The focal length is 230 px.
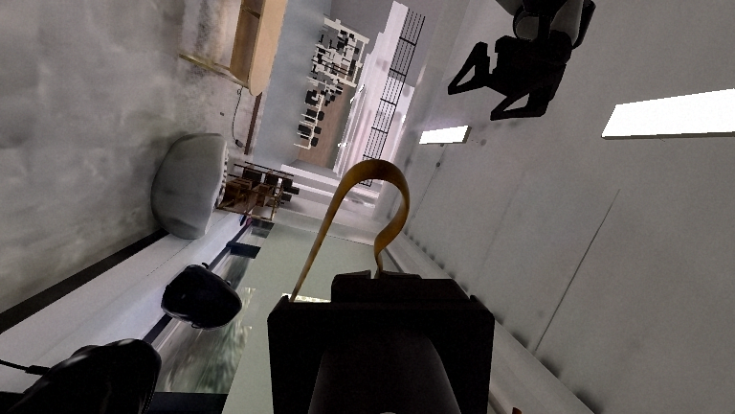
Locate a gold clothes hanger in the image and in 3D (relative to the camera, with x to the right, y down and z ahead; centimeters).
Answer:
(383, 241), at (1.0, 2.2, 14.8)

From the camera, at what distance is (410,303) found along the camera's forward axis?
108 millimetres

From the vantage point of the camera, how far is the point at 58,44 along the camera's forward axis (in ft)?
2.904

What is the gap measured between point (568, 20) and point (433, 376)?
463mm

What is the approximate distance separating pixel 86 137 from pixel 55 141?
0.140 m

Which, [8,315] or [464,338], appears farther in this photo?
[8,315]

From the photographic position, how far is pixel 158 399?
3.345 feet

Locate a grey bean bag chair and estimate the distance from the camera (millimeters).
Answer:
[192, 169], 1666 millimeters

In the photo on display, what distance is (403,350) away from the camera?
86 mm

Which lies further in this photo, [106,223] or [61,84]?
[106,223]

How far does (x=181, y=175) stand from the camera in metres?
1.656

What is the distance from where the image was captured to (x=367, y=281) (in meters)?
0.128

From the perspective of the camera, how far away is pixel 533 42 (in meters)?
0.321

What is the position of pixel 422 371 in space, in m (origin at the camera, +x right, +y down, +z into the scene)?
(0.019, 0.056, 0.079)

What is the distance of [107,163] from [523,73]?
6.069 feet

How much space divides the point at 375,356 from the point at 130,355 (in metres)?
1.223

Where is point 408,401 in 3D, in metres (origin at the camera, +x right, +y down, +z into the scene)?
(0.012, 0.056, 0.067)

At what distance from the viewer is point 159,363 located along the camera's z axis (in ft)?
2.837
